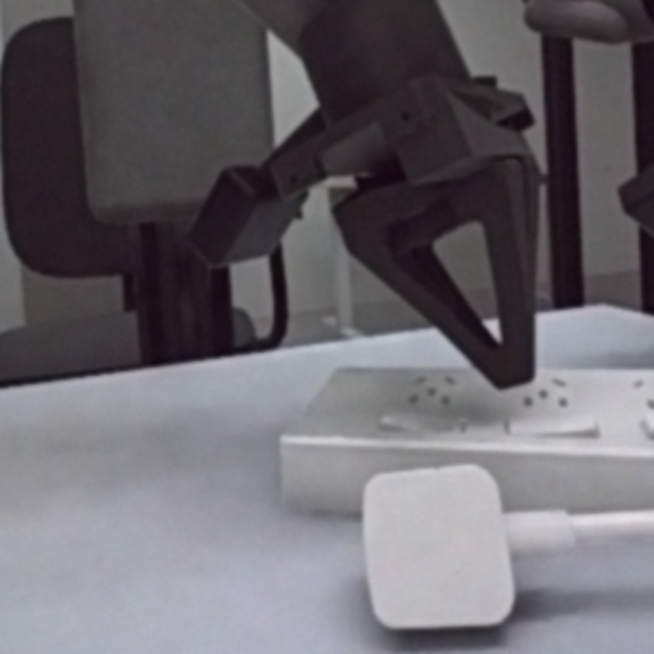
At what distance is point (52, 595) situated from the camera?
0.206 metres

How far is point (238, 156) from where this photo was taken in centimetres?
57.3

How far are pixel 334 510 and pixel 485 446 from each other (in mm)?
57

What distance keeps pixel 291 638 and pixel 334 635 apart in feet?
0.035

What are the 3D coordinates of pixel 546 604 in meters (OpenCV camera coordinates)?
(0.058, 0.069, 0.186)

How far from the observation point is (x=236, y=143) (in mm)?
570

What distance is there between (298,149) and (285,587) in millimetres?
129

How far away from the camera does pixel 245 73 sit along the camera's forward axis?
22.00 inches

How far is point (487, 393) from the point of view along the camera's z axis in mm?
268

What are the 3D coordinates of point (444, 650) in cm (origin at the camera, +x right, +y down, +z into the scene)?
(2.8, 7.4, 17.3)

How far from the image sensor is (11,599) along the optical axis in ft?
0.675

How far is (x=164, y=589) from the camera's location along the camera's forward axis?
20.5cm

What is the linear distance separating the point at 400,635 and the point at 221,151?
0.468m

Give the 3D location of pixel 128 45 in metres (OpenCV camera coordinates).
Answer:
(-0.170, -0.244, 0.526)

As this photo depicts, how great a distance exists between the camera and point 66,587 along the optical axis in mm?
210

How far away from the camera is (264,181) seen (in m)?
0.270
